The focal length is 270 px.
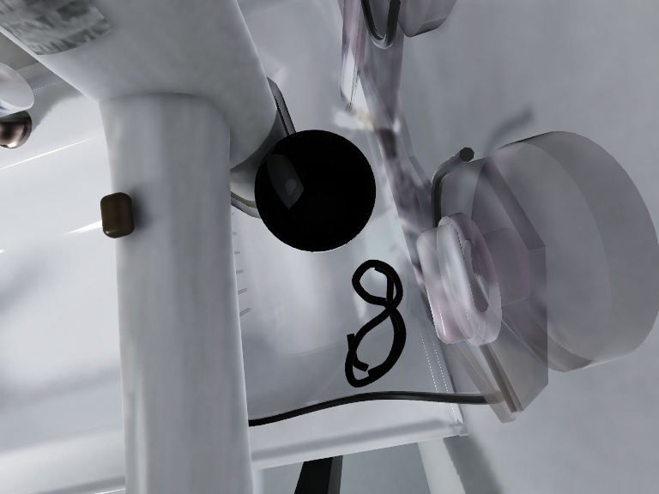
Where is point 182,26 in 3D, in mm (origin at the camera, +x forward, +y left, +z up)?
(81, 44, 67)

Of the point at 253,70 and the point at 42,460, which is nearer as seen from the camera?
the point at 253,70

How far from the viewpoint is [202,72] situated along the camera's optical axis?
0.094 metres

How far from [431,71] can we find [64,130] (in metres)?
0.413

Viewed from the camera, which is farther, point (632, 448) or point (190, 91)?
point (190, 91)

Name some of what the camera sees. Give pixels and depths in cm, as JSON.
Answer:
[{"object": "black looped cord", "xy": [396, 315], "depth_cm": 14.7}]

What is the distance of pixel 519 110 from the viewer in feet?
0.258

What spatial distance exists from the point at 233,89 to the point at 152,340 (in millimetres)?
97

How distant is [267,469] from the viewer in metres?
1.004

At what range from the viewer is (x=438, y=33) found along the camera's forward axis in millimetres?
113

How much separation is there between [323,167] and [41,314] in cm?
55.2

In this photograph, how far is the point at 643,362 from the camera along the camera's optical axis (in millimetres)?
61

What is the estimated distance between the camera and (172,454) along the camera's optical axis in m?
0.085

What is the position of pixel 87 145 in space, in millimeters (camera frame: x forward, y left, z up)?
(322, 289, 122)

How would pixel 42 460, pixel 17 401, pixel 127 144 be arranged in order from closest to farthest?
1. pixel 127 144
2. pixel 42 460
3. pixel 17 401

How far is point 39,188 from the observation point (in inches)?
14.20

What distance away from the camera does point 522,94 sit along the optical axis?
76 millimetres
